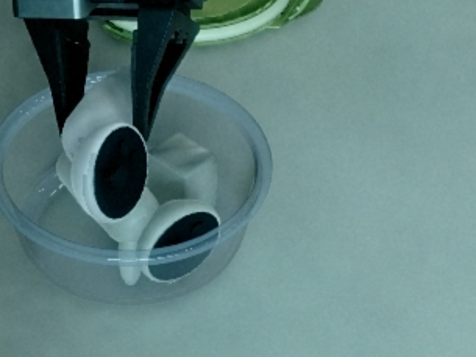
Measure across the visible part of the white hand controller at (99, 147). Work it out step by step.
Real size ~ 4.5 cm
Opposite edges: (65, 154), (143, 139)
Size in pixels = sqrt((143 - 65)**2 + (154 - 139)**2) = 79 px
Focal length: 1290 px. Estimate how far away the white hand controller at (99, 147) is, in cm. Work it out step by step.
Depth = focal length * real size / size in pixels = 1290 * 4.5 / 79 = 73.5 cm
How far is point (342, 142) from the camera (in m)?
0.87
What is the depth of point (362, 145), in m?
0.86
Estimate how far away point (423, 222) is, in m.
0.80
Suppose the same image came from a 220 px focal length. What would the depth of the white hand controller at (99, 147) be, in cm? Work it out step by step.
Depth = focal length * real size / size in pixels = 220 * 4.5 / 79 = 12.5 cm
